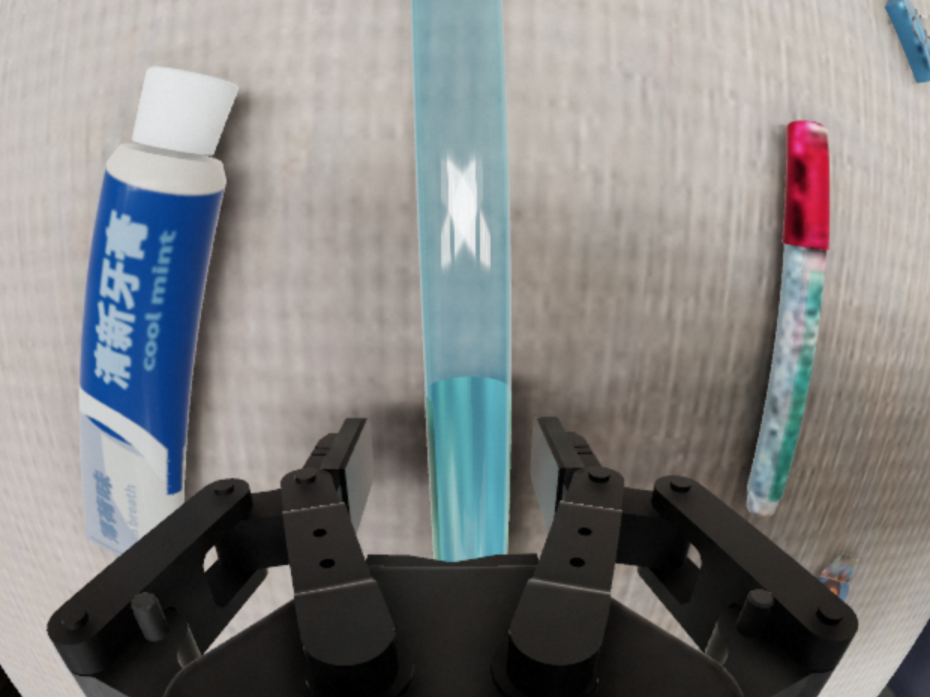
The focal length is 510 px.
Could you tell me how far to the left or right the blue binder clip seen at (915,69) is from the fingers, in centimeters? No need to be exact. About 19cm right, I think.
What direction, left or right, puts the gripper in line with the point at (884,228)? That's right.
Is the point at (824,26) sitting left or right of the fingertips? Hmm, right.
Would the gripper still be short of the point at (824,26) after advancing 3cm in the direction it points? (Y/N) N
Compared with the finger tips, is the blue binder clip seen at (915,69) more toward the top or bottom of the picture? The blue binder clip seen at (915,69) is nearer the top of the picture than the finger tips.
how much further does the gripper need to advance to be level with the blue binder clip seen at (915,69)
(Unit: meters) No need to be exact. It's 0.01m.
